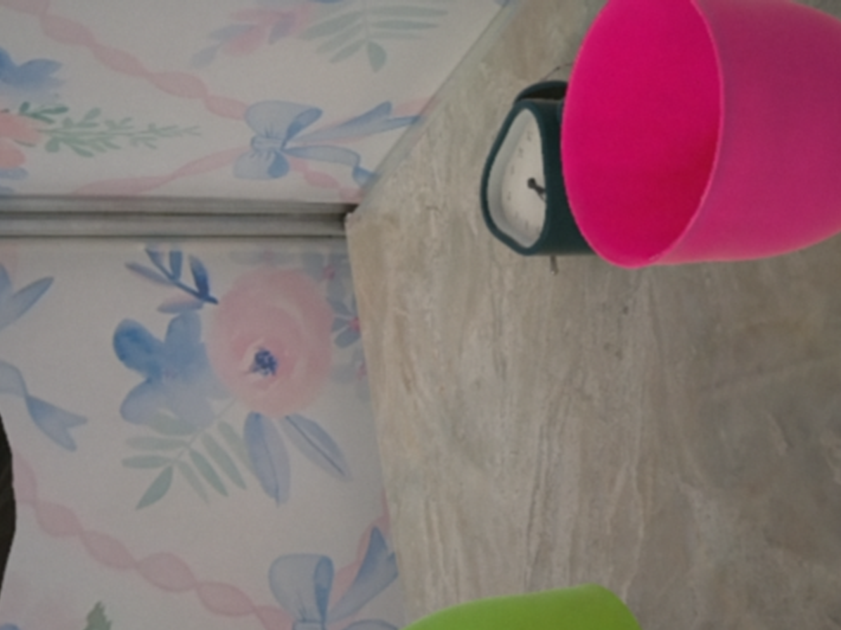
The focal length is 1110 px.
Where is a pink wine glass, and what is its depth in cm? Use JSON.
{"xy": [699, 96], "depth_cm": 37.6}
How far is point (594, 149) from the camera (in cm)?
36.8
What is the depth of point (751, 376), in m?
0.536
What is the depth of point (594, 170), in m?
0.368
